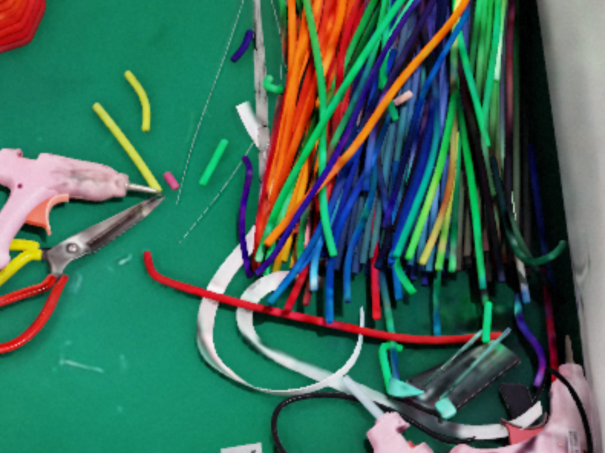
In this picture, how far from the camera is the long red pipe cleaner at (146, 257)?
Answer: Approximately 2.17 metres.
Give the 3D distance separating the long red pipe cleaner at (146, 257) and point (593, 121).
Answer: Close to 0.37 metres.
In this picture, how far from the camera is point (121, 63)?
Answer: About 2.26 metres.
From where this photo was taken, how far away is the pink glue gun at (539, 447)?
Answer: 2.07 metres.
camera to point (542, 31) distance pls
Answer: I'd estimate 2.26 metres.
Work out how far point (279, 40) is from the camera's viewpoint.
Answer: Depth: 2.27 metres.
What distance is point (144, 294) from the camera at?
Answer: Roughly 2.16 metres from the viewpoint.
